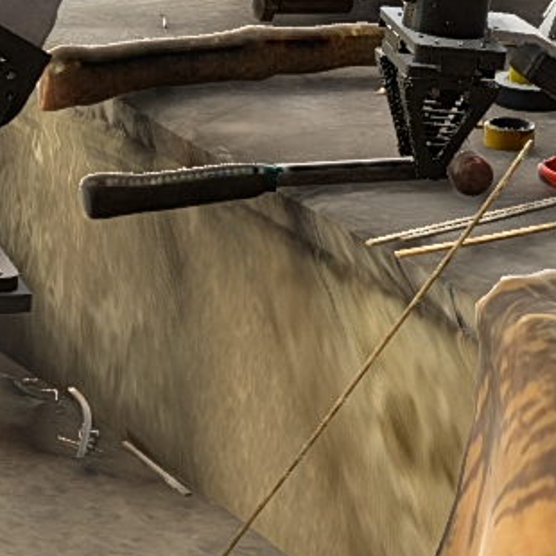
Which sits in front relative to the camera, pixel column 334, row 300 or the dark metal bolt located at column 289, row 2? Pixel column 334, row 300.
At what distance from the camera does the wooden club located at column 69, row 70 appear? Roughly 3.02 m.
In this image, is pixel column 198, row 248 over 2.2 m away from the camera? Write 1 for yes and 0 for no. 1
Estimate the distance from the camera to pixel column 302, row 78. Roughly 3.13 m.
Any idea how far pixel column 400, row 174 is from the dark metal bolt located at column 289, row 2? Roughly 0.43 m.
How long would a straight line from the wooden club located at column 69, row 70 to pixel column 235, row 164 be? Roughly 0.22 m.
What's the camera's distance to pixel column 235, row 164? Roughly 2.85 m.
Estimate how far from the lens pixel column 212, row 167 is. Roughly 2.85 m.
